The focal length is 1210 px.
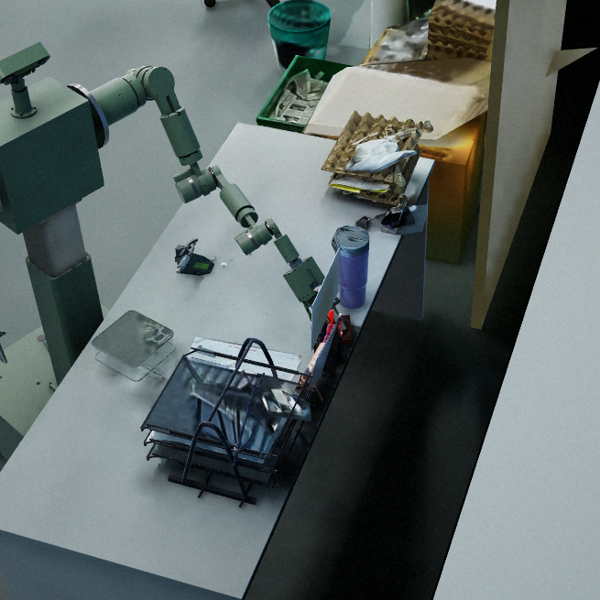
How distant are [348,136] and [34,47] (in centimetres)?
124.3

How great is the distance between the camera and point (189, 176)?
3.535 metres

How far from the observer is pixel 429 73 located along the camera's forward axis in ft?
15.609

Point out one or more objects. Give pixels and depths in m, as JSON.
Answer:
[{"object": "dark tapered device stand", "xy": [189, 260], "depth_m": 3.728}, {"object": "clear plastic container", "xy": [132, 353], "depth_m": 3.339}, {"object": "dark rectangular panel", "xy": [330, 356], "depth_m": 3.309}, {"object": "black mesh tray rack", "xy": [216, 409], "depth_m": 2.918}, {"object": "crumpled white sheet", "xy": [373, 155], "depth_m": 3.777}]

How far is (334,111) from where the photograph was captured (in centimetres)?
457.4

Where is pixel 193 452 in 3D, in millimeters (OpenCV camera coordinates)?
(-261, 375, 2981)

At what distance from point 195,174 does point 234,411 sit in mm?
823

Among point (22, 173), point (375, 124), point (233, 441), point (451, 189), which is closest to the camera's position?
point (233, 441)

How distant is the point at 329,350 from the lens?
329.5 centimetres

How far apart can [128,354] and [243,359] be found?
1.454 ft

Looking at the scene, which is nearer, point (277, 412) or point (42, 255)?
point (277, 412)

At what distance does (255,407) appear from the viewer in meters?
3.052

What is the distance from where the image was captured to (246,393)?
3088mm

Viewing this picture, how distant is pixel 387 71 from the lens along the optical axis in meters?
4.766

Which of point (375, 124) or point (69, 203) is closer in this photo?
point (69, 203)

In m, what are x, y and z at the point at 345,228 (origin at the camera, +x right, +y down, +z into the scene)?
(0.130, -0.203, 3.441)

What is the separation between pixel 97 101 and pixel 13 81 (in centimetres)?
28.5

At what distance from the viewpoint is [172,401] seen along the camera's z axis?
307.8 cm
